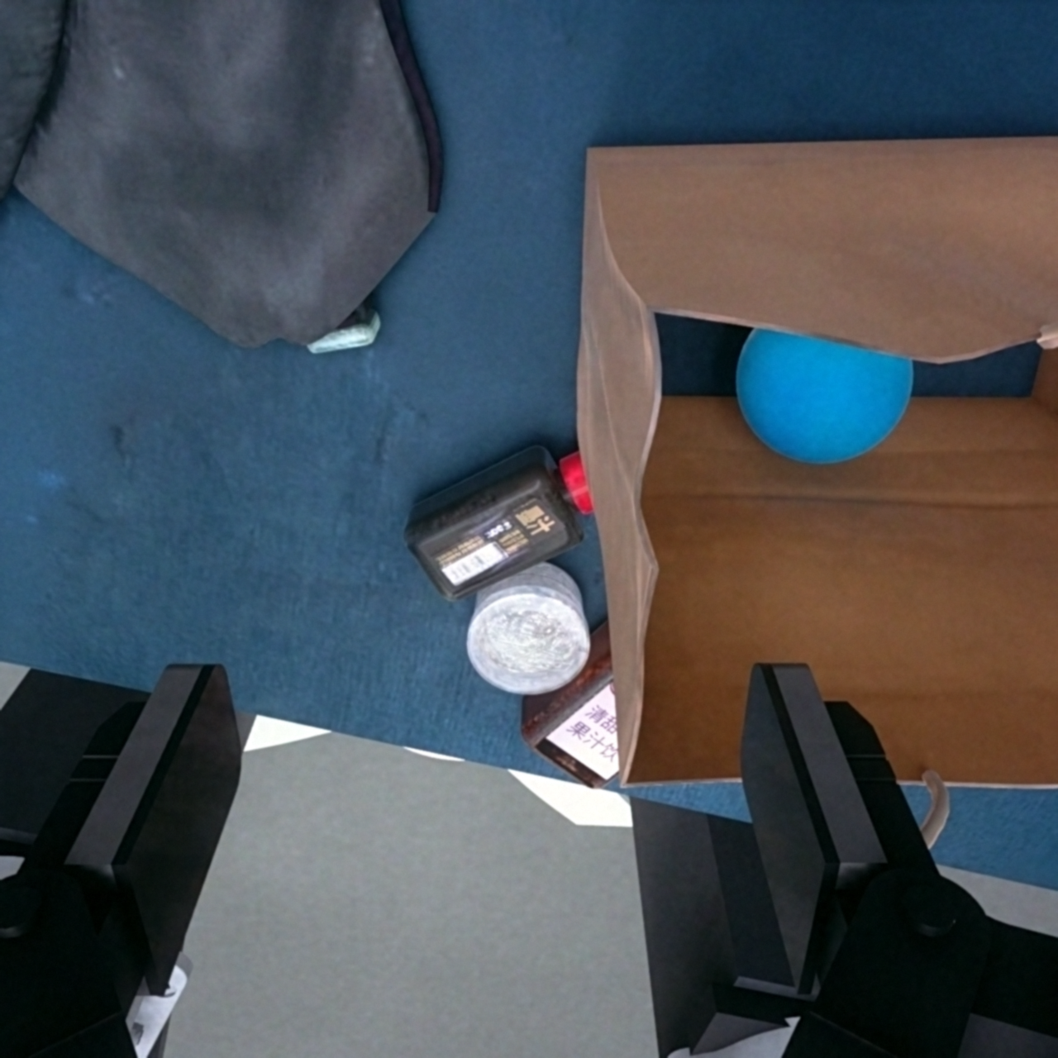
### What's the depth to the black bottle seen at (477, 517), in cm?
43.3 cm

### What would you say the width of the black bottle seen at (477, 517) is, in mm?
49 mm

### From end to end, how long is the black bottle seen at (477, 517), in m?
0.075 m

